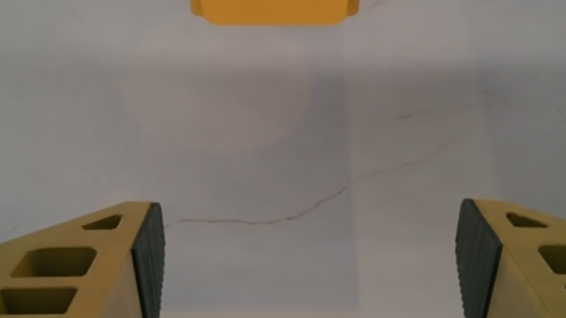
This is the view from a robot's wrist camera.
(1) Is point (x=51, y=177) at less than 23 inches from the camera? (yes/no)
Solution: yes
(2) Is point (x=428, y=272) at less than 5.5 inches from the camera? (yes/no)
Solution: no
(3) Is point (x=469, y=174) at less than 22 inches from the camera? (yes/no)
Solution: yes
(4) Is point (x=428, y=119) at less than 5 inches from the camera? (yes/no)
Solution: no
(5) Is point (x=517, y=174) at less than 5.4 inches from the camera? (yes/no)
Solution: no
